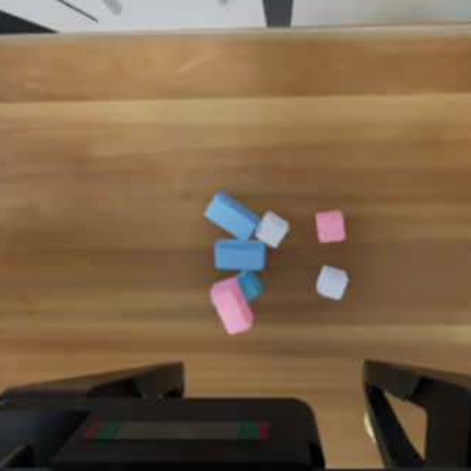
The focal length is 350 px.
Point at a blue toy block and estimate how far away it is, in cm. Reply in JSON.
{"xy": [255, 256], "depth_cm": 28.3}
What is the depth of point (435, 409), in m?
0.095
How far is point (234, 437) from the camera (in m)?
0.063
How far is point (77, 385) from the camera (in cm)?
8.6
